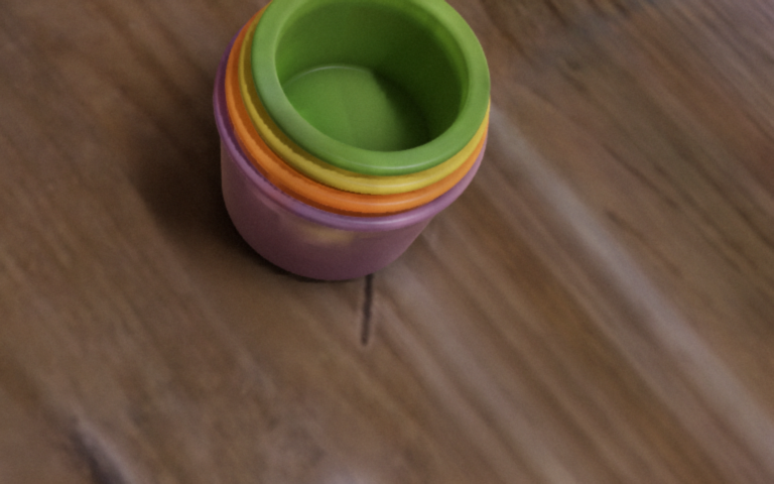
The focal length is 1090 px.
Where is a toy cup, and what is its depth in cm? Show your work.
Location: (306, 78)
Edges: (255, 88), (490, 88)
Size in pixels = 490 - 255 = 235 px
True size ≈ 4.9 cm
Depth = focal length × true size / size in pixels = 1090 × 4.9 / 235 = 22.7 cm
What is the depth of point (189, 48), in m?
0.281
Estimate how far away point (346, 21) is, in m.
0.241
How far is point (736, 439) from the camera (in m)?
0.266
